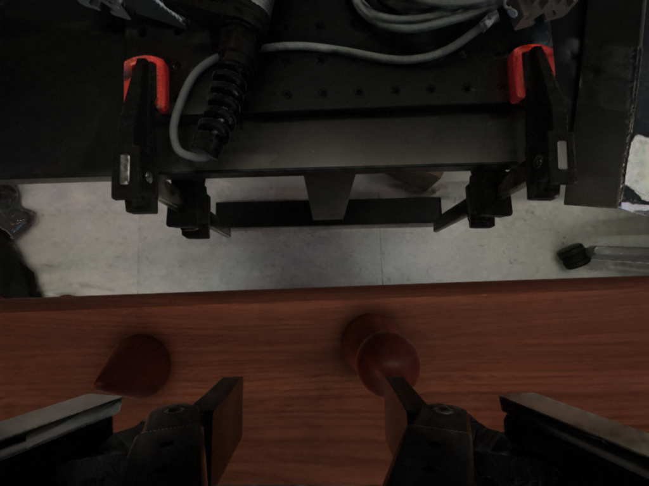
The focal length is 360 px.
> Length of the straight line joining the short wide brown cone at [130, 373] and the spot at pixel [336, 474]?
Approximately 13.8cm.
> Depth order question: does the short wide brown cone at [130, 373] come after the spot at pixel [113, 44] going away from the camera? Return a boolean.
false
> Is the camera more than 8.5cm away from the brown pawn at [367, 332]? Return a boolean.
true
